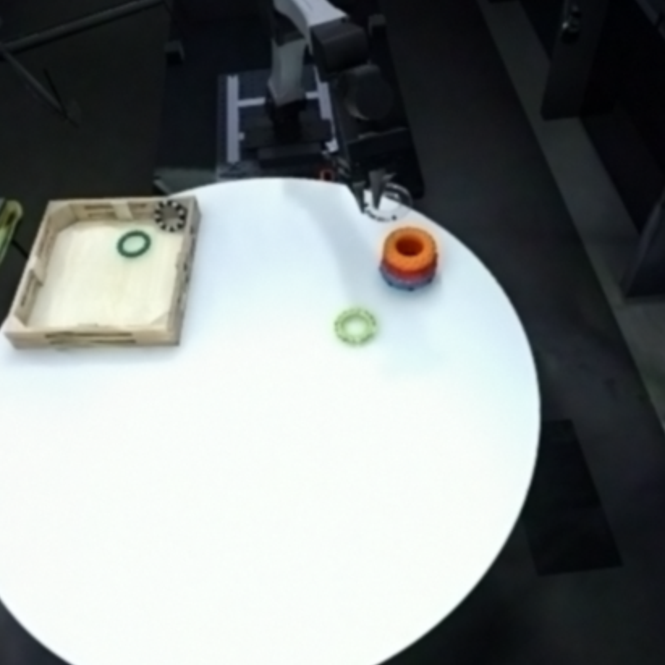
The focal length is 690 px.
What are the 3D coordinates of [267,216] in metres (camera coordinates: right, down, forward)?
(-0.123, -0.223, 1.304)

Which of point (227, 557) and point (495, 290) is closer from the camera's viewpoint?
point (227, 557)

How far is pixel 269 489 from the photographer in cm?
100.4

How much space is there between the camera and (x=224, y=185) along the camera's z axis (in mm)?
1357

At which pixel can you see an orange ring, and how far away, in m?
(429, 248), 1.136 m

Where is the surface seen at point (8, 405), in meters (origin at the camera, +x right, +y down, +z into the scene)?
(-0.518, 0.116, 1.105)

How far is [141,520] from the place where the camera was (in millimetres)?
989

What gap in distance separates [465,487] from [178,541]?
1.336ft

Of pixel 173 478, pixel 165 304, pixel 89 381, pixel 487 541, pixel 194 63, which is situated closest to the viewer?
pixel 487 541

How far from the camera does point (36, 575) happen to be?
95.5cm

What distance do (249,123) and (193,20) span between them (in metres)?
0.53

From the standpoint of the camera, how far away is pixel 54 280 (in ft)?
4.07

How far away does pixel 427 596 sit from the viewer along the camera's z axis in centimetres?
91.3

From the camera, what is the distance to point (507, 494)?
98.1cm

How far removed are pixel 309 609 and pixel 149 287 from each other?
611 mm

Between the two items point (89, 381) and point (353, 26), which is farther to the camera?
point (89, 381)

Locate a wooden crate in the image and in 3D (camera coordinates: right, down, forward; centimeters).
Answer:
(72,249), at (-48.8, -15.5, 127.9)

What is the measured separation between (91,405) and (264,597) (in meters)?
0.41

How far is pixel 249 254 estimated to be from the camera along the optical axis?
1.25 m
